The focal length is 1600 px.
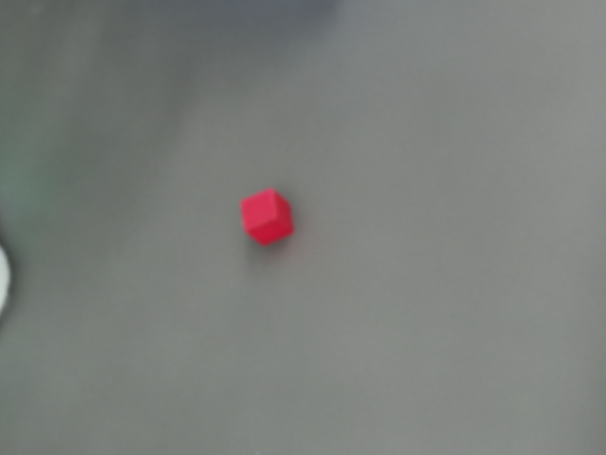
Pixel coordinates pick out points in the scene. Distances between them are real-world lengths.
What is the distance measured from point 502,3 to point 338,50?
181 millimetres

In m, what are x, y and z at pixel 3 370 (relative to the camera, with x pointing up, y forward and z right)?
(-0.143, 1.659, -0.298)

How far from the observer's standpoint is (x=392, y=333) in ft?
4.737

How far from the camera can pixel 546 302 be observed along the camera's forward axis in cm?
137.8

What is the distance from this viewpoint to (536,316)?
1.377 m

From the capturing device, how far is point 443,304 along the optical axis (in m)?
1.430

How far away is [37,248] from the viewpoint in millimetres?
1710

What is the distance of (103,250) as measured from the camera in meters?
1.662

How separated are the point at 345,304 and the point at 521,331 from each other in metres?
0.184

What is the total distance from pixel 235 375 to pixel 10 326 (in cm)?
29.1

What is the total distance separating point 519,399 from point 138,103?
0.591m

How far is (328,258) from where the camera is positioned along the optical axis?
4.973 feet

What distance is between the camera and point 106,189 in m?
1.698

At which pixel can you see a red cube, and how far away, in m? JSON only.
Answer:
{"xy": [267, 218], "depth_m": 1.527}

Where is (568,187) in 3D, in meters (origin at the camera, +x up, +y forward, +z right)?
(0.036, 1.416, 0.236)
